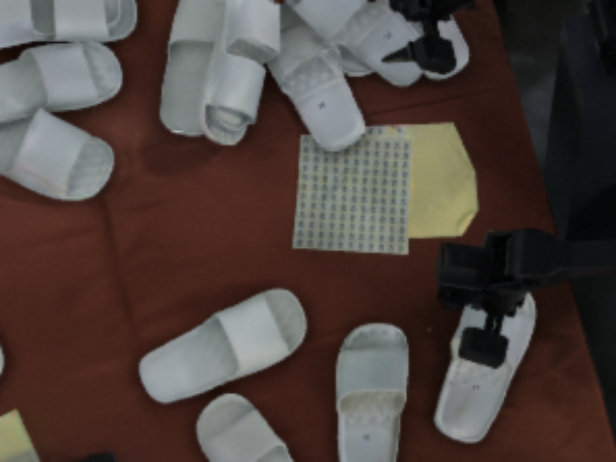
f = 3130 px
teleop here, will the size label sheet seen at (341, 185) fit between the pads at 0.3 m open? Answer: yes
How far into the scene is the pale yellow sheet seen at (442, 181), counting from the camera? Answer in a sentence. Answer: The camera is 4.46 m from the pale yellow sheet seen at (442, 181).
